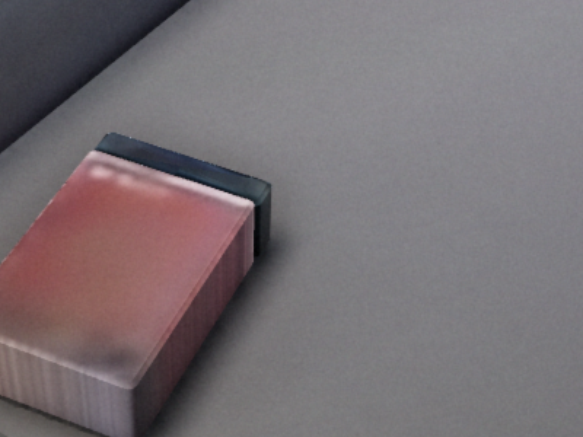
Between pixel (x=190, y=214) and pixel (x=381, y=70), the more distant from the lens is pixel (x=381, y=70).
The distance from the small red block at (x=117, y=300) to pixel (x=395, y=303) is four centimetres.
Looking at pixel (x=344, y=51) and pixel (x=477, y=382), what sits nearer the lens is pixel (x=477, y=382).
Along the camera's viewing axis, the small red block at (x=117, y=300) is nineteen centimetres out.
